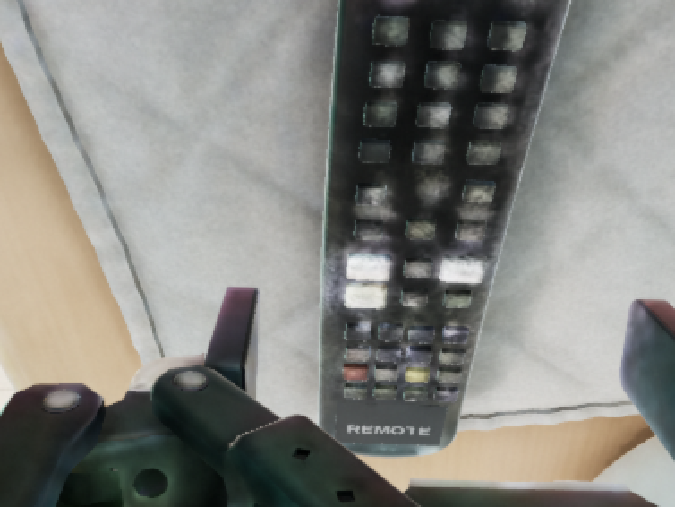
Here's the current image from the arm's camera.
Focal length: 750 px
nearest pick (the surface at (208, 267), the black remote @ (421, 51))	black remote @ (421, 51)
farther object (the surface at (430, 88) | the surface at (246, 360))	surface at (430, 88)
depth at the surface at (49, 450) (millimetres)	100
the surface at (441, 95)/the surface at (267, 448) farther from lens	surface at (441, 95)
